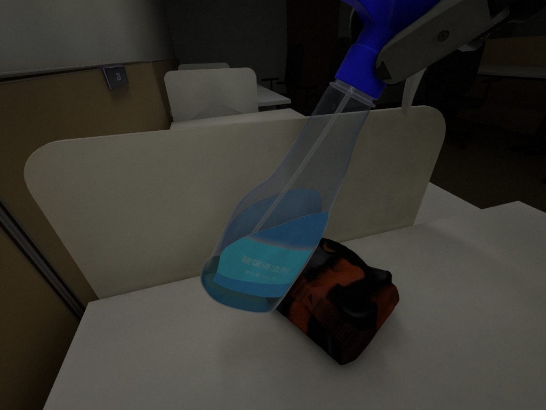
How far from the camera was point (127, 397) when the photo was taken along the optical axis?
0.243 metres

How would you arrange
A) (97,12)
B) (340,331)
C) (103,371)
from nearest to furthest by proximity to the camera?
(340,331), (103,371), (97,12)

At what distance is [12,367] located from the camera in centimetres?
24.8

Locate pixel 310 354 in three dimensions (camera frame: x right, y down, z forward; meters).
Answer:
(0.041, 0.166, 0.269)

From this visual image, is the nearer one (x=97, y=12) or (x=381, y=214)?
(x=381, y=214)

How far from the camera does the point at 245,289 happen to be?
22.1 cm

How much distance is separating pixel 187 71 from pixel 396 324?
5.253 feet

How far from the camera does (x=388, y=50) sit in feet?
0.417

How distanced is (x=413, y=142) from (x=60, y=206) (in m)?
0.474

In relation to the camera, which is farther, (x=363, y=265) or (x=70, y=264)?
(x=70, y=264)

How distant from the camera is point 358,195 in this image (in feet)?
1.279

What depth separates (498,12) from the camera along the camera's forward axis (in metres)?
0.109

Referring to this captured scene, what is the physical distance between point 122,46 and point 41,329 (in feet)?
3.748

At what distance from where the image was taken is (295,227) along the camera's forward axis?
7.39 inches

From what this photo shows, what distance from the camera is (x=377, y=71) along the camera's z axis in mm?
136

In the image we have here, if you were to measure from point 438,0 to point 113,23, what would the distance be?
4.082 feet

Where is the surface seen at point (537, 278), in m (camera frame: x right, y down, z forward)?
(0.369, 0.103, 0.337)

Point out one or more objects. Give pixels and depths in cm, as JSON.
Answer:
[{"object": "spray bottle", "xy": [296, 206], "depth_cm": 18.1}]
